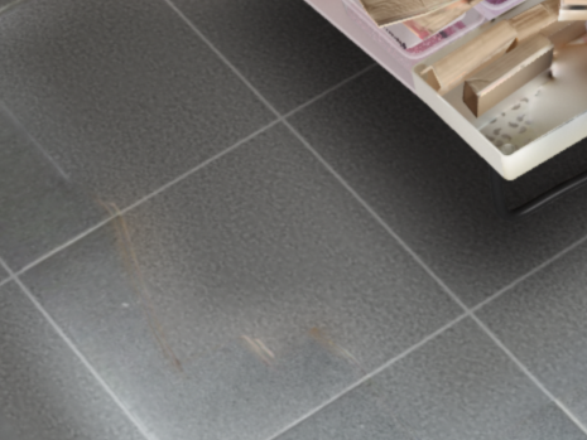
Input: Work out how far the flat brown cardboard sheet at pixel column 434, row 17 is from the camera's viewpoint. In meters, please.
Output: 3.18 metres
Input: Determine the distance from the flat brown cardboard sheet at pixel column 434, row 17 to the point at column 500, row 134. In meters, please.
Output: 0.16 metres
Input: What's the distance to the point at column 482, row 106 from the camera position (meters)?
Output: 3.20 metres
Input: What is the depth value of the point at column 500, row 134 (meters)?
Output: 3.19 metres
